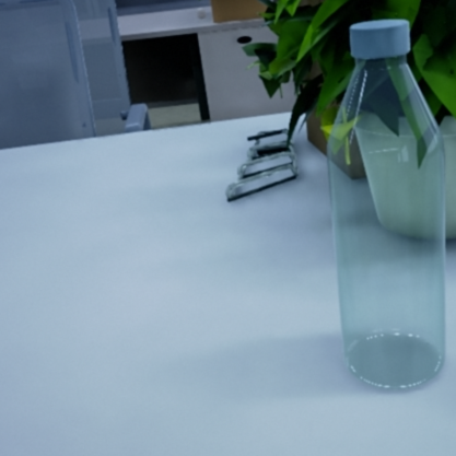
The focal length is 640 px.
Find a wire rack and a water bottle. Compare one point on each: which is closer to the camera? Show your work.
Wire rack: pixel (275, 151), depth ≈ 89.7 cm
Water bottle: pixel (399, 285), depth ≈ 37.0 cm
Depths: 37.0 < 89.7
Closer: water bottle
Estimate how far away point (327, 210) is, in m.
0.690
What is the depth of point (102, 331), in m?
0.505
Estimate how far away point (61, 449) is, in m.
0.384
